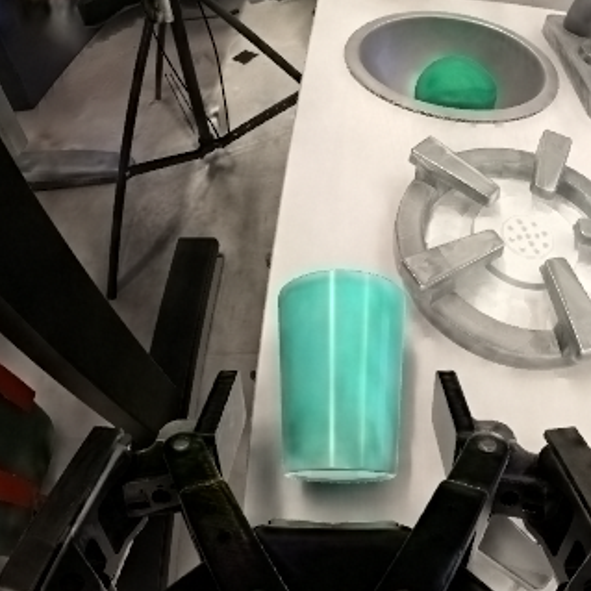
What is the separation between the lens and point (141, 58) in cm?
62.5

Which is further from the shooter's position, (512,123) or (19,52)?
(19,52)

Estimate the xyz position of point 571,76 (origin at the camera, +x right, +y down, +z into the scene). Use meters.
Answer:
(0.205, -0.165, 0.302)

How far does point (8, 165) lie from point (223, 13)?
0.517 meters

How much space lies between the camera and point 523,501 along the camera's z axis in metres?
0.115

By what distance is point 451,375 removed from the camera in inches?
6.17

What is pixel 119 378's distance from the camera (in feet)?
1.543

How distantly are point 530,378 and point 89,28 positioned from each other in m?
1.599

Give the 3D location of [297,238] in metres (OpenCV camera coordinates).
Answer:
(0.001, -0.028, 0.242)

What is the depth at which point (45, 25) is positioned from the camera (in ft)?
3.568

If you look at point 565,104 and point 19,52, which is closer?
point 565,104

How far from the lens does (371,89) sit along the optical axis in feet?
0.992

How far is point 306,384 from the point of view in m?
0.158

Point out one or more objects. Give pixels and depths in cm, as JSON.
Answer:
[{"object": "teal cup", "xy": [338, 417], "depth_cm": 15.0}, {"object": "grey sink bowl", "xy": [521, 73], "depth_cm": 34.4}]

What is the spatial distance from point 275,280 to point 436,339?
0.079 metres

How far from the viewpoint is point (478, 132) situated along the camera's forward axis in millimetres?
277

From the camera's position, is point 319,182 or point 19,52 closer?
point 319,182

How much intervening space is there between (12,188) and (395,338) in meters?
0.277
